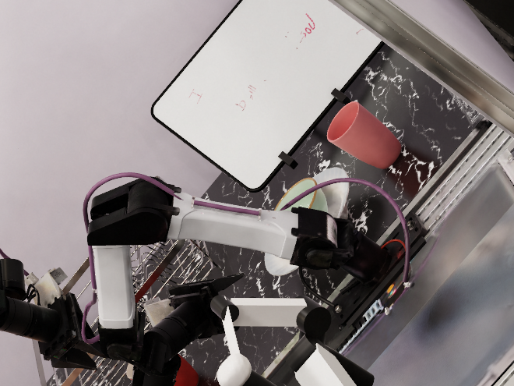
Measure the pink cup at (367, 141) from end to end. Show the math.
True span ≈ 12.3 cm
Opposite edges: (335, 115), (393, 163)
Apparent span = √((393 − 335)² + (163 − 115)²) = 75 px
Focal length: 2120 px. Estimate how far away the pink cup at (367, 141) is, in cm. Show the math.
Distance = focal length × true span ÷ apparent span = 2120 × 12.3 ÷ 75 = 347.7 cm
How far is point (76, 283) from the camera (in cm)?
412.9
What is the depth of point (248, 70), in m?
3.849
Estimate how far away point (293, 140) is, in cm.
374.5
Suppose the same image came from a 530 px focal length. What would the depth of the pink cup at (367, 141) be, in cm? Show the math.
Distance = focal length × true span ÷ apparent span = 530 × 12.3 ÷ 75 = 86.9 cm
